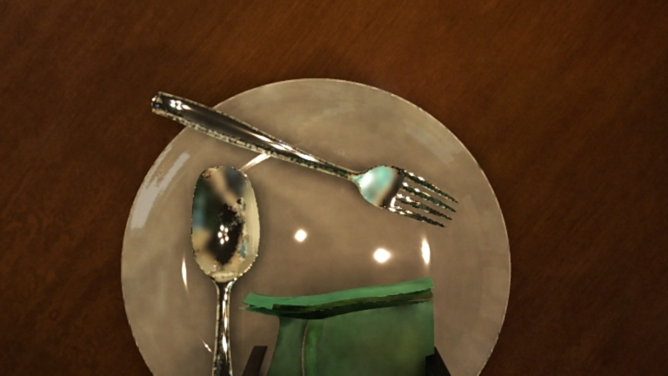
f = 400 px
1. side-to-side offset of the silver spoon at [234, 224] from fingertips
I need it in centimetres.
6.6 centimetres left, roughly.
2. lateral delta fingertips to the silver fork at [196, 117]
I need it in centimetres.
Close to 8.0 centimetres left.
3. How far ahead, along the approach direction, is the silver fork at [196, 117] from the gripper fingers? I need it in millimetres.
Roughly 30 millimetres ahead of the tips.
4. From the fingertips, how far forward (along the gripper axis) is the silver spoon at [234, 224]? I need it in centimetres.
5.4 centimetres from the fingertips.
